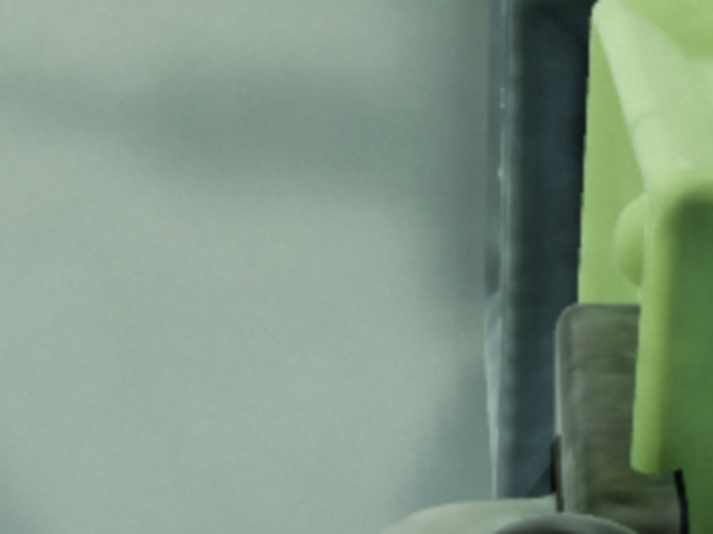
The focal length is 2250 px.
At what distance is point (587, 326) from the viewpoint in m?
0.156

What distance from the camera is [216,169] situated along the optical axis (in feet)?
0.878

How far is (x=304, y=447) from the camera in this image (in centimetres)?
28.1

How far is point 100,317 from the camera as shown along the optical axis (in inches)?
10.83

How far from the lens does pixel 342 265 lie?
271 millimetres

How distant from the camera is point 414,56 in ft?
0.858

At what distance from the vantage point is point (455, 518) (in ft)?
0.450

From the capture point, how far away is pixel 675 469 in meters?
0.134
